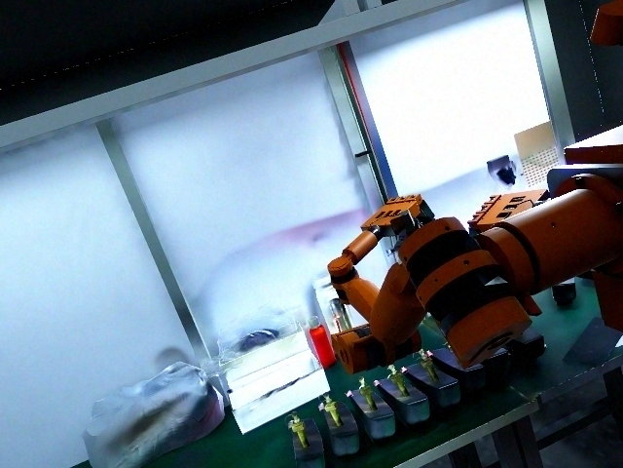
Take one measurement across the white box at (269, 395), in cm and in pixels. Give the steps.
Physical span ≈ 25.8 cm
Edges: (232, 414), (323, 369)
Span in pixels = √((323 − 232)² + (414 − 369)²) = 102 px
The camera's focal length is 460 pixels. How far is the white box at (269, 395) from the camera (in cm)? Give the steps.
Distance = focal length × physical span / span in pixels = 460 × 25.8 / 102 = 116.4 cm
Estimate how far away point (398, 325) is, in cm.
71.7
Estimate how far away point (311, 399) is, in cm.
122.8
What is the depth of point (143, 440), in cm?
120.6
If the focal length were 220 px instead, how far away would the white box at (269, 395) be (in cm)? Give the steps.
Distance = focal length × physical span / span in pixels = 220 × 25.8 / 102 = 55.6 cm
